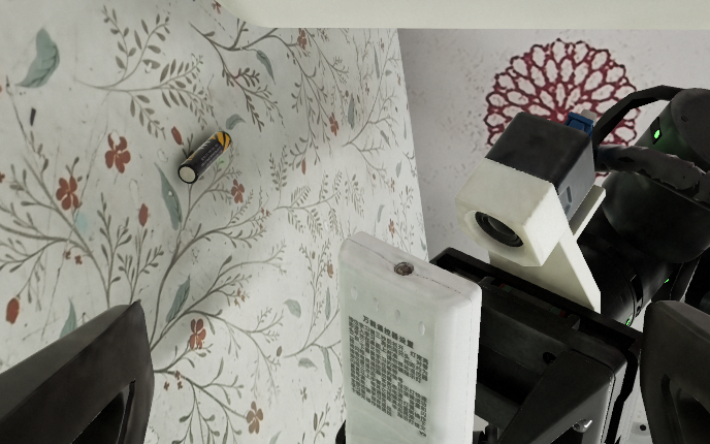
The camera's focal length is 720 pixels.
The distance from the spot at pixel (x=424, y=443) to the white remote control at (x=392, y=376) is 0.026 m.
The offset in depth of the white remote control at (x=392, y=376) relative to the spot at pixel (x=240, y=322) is -0.157 m.
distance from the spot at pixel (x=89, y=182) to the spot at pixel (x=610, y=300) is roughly 0.229 m
